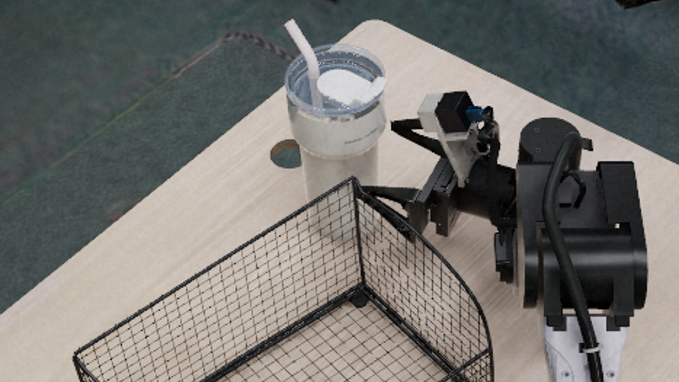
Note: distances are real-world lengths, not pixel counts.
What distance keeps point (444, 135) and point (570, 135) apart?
30.1 centimetres

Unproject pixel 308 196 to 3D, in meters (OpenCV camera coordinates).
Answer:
(-0.033, 0.006, 1.429)

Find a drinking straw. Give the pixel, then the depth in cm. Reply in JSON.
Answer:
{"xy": [290, 25], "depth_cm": 132.8}

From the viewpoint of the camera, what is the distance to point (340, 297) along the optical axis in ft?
4.54

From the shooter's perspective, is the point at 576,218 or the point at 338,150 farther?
the point at 338,150

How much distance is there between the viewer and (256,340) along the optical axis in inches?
52.96

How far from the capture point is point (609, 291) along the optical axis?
3.273 feet

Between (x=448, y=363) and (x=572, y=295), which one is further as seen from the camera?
(x=448, y=363)

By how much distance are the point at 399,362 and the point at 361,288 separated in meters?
0.10

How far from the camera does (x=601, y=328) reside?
3.268 feet

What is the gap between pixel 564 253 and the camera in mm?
976

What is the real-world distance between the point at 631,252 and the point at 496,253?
0.28 meters

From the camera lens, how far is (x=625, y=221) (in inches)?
39.97

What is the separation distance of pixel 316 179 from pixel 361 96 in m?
0.13

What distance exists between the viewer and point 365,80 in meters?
1.33

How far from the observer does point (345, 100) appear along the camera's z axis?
1.31m

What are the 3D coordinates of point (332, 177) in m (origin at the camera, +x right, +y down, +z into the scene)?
(-0.007, -0.013, 1.376)

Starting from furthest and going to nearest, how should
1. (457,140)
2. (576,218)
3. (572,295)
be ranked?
1. (457,140)
2. (576,218)
3. (572,295)
